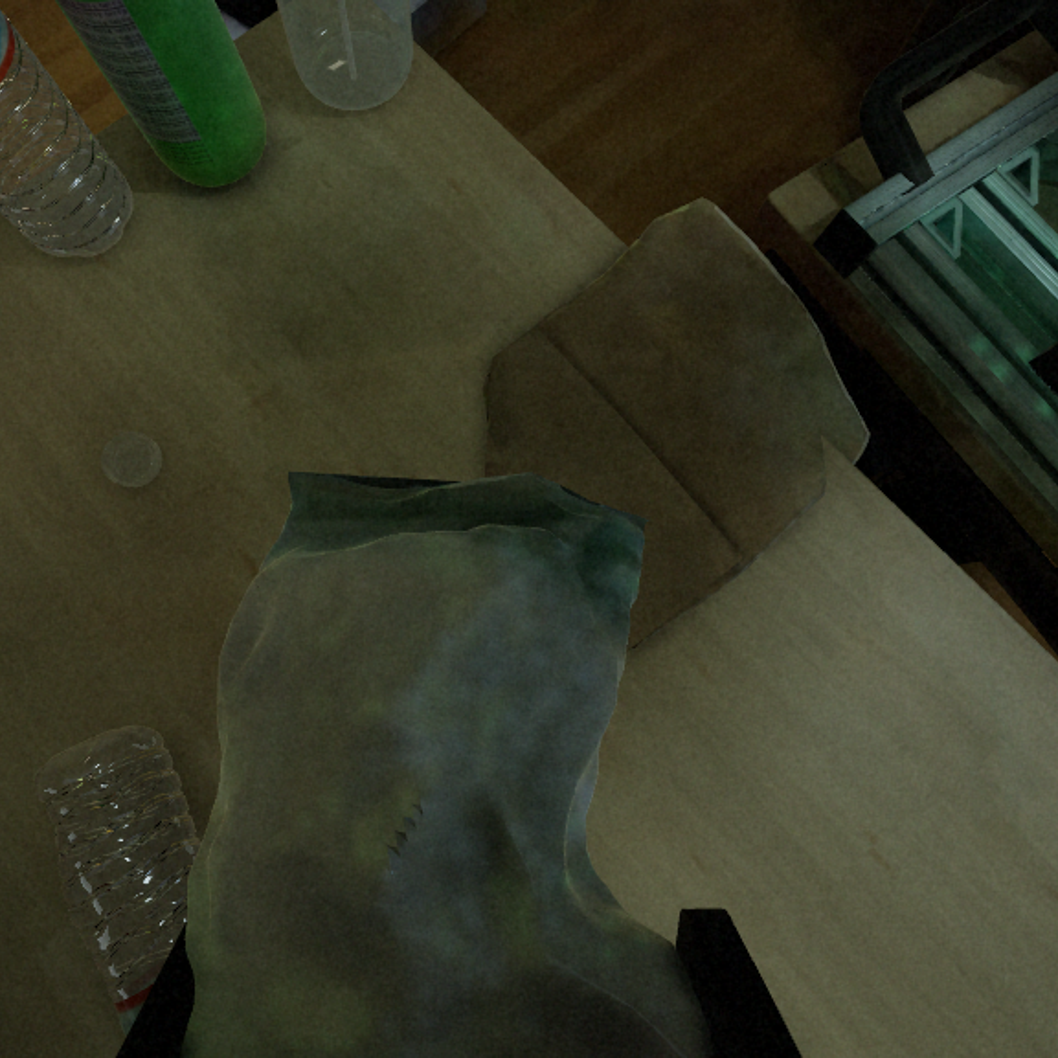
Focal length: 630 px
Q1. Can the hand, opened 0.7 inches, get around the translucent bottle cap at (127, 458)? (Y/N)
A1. N

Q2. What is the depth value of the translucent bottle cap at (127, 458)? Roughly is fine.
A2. around 13 inches

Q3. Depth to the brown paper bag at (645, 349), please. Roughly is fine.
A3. around 13 inches

